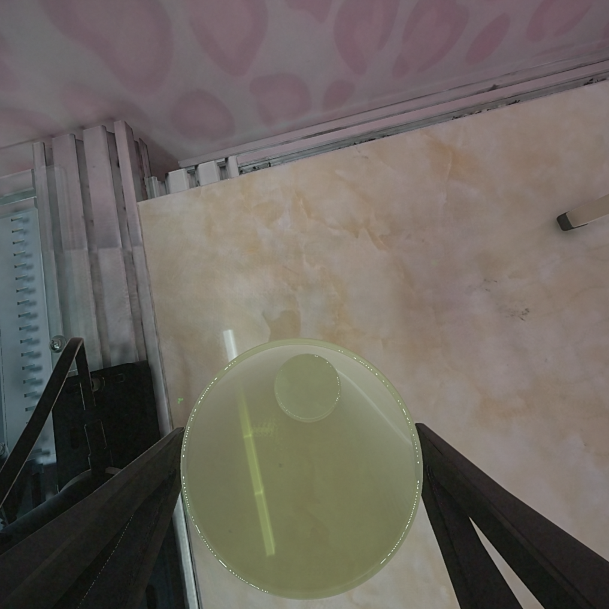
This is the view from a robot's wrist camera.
Input: Is it the point at 476,42 or the clear green cup at 312,416 that's closer to the camera?
Output: the clear green cup at 312,416
Input: Is the point at 461,205 less than 20 inches out from the lens? Return a boolean.
Output: true
Input: i need the depth for the point at 400,269
No need to be exact. Spell it out.
Output: seven inches
Input: Could you estimate how far the point at 337,25 is from the camera? No need to be exact. Spell it out.
Output: seven inches
Input: What distance is the point at 523,433 from the camera at? No need to be exact. Spell it out.
Output: six inches
